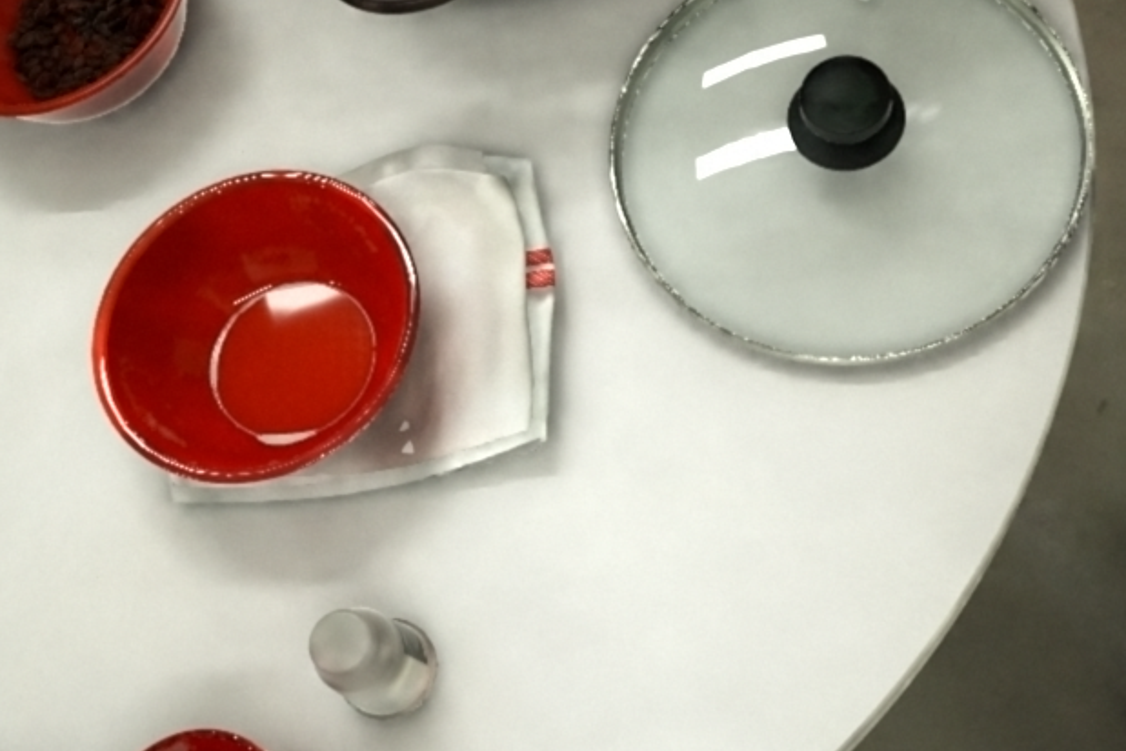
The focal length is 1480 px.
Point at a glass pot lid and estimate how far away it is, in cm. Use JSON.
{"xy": [864, 102], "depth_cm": 71.5}
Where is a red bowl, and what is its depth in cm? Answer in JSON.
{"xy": [371, 328], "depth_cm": 76.2}
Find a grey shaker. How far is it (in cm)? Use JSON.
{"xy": [382, 651], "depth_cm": 64.2}
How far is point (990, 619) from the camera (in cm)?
139.3
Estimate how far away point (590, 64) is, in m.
0.81
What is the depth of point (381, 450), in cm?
73.1
